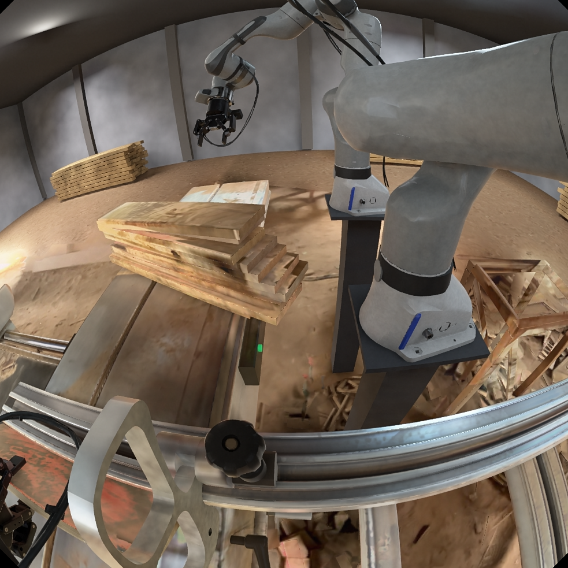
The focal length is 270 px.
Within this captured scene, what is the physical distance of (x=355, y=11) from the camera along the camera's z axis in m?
0.444

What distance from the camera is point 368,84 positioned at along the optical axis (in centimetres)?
18.9

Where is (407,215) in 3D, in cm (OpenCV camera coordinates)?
(14.7, -8.1, 29.1)

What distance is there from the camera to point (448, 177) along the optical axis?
264mm

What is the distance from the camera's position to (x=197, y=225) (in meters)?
0.413

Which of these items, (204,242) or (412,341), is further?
(204,242)

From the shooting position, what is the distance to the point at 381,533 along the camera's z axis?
7.65 inches

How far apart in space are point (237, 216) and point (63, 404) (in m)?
0.401

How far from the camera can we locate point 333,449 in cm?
23.0

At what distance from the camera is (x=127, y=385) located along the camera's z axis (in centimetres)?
36.6

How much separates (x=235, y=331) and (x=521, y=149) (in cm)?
49.7

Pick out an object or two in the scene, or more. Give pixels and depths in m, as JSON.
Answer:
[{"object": "long wooden plank", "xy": [200, 290], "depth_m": 0.492}, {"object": "yellow brown plank", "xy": [156, 220], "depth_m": 0.449}]

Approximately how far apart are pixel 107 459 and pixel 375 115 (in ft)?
1.011

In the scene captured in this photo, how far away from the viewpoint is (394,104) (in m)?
0.184

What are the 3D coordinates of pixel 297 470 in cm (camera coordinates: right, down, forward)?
(1.3, 18.7, 22.7)

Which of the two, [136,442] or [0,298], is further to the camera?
[0,298]

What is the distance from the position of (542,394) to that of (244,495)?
1.274ft

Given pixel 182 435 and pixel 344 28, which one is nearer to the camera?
pixel 182 435
